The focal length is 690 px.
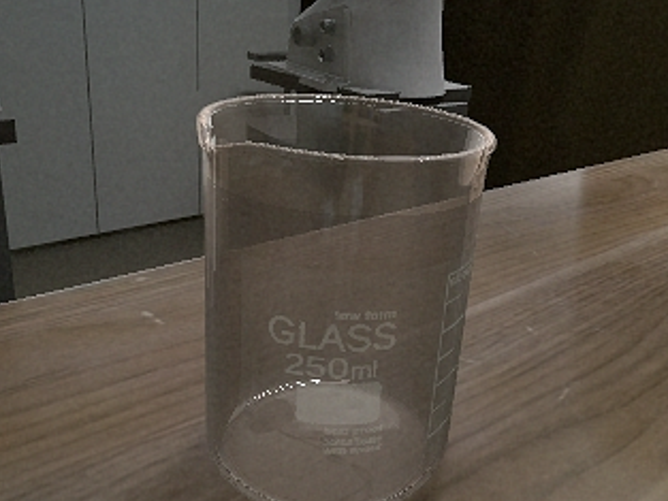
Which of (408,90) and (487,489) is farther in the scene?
(408,90)

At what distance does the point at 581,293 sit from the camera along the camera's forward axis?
31.3cm

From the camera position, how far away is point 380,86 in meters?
0.726

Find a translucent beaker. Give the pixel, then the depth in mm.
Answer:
(310, 427), 163 mm

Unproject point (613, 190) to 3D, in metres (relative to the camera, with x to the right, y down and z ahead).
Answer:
(0.201, -0.043, 0.480)

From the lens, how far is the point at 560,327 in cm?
28.0

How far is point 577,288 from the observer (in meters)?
0.317

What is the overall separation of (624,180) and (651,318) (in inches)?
9.74

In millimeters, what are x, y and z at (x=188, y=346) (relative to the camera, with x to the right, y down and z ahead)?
(-51, 34, 253)

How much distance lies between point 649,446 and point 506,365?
0.189 feet

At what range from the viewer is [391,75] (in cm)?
72.4

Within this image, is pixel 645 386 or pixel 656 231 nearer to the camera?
pixel 645 386

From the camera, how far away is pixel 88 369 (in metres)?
0.237

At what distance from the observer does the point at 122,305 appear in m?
0.279

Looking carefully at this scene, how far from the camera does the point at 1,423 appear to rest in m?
0.209

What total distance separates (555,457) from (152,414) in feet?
0.400

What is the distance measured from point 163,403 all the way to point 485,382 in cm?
10.7

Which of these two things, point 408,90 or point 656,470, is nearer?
point 656,470
